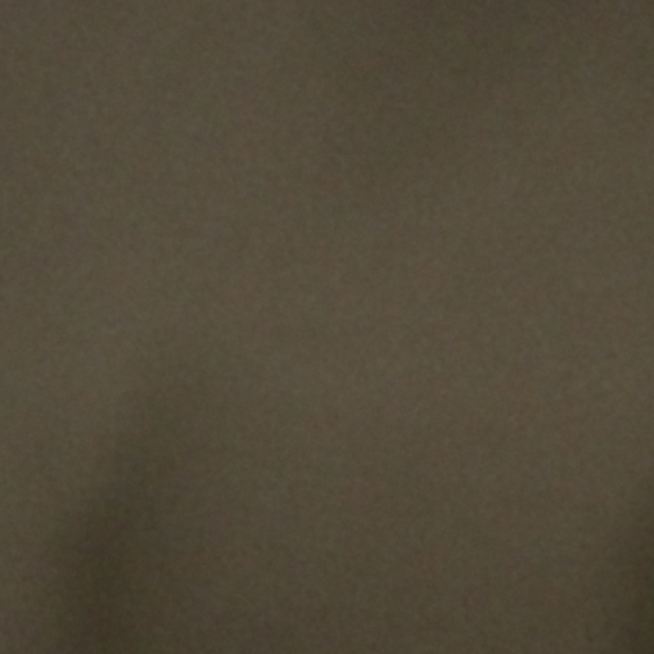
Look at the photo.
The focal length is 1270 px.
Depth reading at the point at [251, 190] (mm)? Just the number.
122
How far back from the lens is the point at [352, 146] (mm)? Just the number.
119
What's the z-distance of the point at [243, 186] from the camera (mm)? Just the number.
122
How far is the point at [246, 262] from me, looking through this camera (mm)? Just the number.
125
